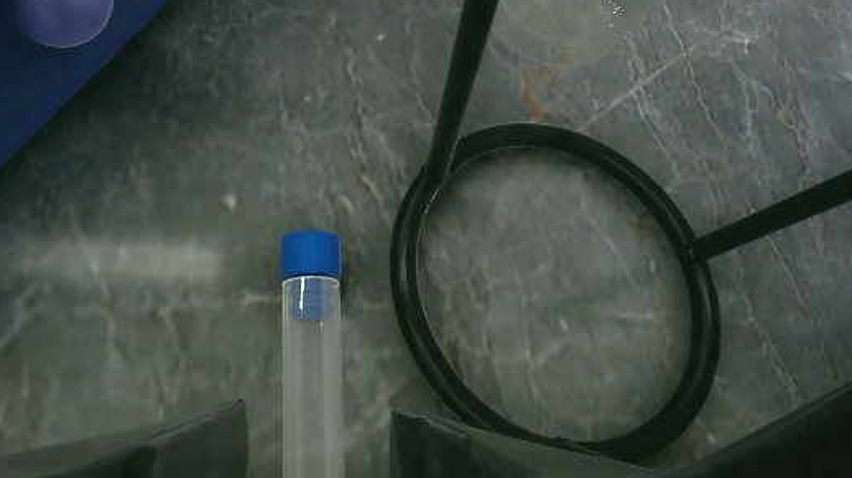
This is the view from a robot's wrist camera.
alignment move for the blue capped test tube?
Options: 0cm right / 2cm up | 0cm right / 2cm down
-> 0cm right / 2cm down
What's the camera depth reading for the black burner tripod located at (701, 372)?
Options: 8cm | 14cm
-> 14cm
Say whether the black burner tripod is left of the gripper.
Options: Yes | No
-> No
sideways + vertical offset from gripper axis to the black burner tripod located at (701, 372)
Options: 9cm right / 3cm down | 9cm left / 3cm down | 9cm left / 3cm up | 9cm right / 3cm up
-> 9cm right / 3cm down
